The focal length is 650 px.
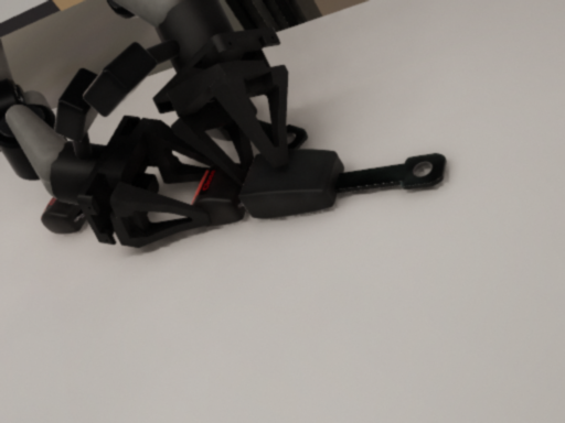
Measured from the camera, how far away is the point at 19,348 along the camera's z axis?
1.920 ft

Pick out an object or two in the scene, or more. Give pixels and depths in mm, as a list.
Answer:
- black buckle receiver (317, 182): 487 mm

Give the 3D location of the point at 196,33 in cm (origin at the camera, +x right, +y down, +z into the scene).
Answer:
(-6.5, -13.6, 49.8)

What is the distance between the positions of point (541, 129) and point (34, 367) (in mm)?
444

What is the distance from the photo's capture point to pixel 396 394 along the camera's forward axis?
37.0 centimetres

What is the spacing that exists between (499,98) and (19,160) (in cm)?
41.9

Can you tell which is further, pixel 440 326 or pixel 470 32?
pixel 470 32

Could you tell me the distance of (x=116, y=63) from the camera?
443mm

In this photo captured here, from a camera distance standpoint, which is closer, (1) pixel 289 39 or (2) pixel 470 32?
(2) pixel 470 32

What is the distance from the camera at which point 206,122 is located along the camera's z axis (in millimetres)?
531

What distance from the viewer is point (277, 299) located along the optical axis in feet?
1.525

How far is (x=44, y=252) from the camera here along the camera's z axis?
26.49 inches

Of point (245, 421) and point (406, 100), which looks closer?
point (245, 421)

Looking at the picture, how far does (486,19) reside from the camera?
553 millimetres

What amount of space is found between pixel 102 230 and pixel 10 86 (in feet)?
0.606

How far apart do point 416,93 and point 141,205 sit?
242 millimetres

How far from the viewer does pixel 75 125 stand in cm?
50.0

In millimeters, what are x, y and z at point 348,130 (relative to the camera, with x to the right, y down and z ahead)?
(55, -68, 550)
